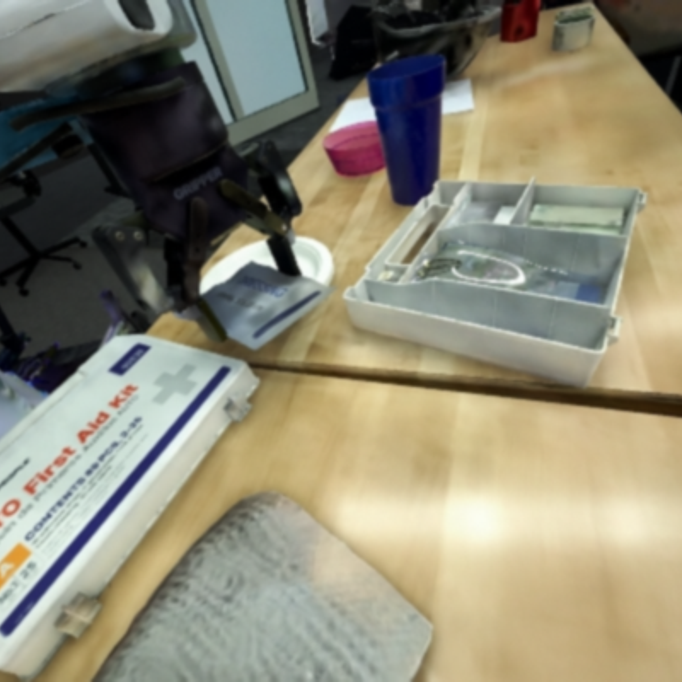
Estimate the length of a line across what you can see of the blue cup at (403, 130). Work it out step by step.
Physical span ≈ 7.3 cm
Endpoints: (378, 130), (441, 130)
Apparent span = 441 − 378 = 63 px
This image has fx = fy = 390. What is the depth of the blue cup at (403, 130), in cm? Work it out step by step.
Distance from the camera = focal length × physical span / apparent span = 390 × 7.3 / 63 = 45.2 cm
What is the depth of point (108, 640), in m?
0.229
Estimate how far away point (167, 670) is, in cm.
20.1
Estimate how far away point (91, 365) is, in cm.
39.2
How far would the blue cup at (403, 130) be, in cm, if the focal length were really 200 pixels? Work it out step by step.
Distance from the camera = focal length × physical span / apparent span = 200 × 7.3 / 63 = 23.2 cm
